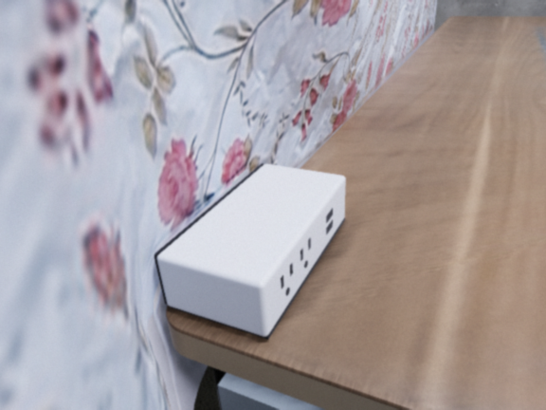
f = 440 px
- Can you tell how far the surface at (44, 319) is from the camera?
- Approx. 14.7 cm.
- Estimate the distance from the camera to the white box near (219, 282).
- Approx. 24.6 cm.
- how much further back is the surface at (412, 15) compared to the surface at (250, 386)
- Approx. 70.5 cm.
- For this image, is the surface at (281, 84) less than 25 cm away from the camera? (Y/N)
- N.
- What's the depth to the surface at (478, 280)?
- Approx. 29.0 cm.
